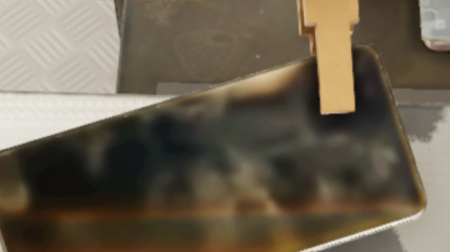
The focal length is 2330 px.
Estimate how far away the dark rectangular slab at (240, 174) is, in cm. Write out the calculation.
Real size ≈ 16.6 cm
Opposite edges: (2, 250), (402, 123)
Apparent size = √((402 - 2)² + (250 - 123)²) = 420 px
Distance from the camera = focal length × real size / apparent size = 2330 × 16.6 / 420 = 92.1 cm
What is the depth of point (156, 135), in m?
0.92
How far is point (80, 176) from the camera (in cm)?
91.3
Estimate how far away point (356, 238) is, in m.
0.96
